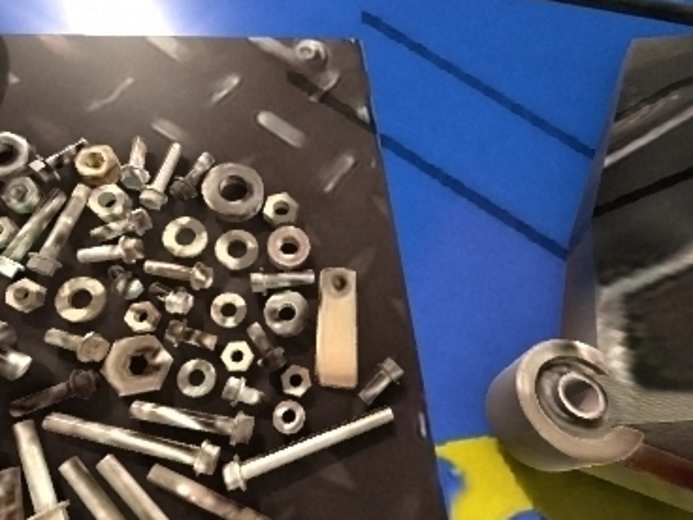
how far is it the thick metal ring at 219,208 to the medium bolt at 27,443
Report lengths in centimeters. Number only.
10.1
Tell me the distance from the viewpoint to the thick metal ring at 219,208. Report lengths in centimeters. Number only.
14.3
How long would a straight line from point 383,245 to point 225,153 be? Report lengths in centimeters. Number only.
7.9
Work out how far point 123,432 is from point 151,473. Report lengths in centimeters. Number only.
1.6
